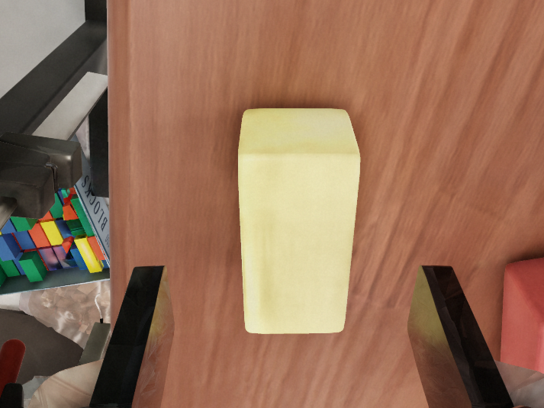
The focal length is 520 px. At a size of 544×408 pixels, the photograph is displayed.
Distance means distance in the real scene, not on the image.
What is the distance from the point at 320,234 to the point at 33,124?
468 mm

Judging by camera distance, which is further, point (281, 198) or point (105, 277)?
point (105, 277)

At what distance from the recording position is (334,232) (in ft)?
0.44

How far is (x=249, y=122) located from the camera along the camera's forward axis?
13.7 cm

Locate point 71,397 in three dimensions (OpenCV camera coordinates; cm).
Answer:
(-3.5, 3.4, 9.2)

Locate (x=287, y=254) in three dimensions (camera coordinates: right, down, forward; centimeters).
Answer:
(0.4, 1.3, 13.7)

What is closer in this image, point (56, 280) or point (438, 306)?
point (438, 306)

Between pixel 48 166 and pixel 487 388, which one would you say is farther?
pixel 48 166

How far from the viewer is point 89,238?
1035mm

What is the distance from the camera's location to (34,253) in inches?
42.37

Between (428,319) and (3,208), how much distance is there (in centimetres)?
21.0

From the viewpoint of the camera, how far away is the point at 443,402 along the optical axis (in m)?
0.10

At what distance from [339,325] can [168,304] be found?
0.181 ft

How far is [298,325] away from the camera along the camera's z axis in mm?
152

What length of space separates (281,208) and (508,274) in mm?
91

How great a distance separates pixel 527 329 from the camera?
0.16 m

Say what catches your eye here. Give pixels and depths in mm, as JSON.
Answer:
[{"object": "yellow block", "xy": [313, 242], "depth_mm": 135}]

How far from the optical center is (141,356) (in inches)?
3.77
